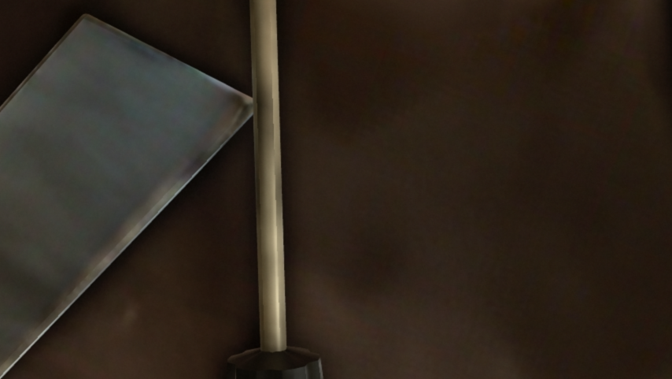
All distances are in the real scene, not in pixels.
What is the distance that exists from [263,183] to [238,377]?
2.8cm

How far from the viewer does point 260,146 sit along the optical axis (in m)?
0.101

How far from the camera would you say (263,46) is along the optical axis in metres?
0.101

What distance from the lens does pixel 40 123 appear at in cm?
10.6

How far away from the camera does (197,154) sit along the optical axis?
10.6 cm

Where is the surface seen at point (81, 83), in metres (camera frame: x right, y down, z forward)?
(-0.039, -0.016, 0.106)

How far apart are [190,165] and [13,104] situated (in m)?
0.029

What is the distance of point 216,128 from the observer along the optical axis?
0.349ft

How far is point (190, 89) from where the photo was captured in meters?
0.106

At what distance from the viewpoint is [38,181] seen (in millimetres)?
106

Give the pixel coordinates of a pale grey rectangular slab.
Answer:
[98, 109]

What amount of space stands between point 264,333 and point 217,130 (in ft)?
0.104

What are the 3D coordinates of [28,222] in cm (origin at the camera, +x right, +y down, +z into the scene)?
(-4.8, 0.5, 10.6)

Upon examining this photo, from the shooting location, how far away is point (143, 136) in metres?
0.106

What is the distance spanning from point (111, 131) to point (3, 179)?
18 mm
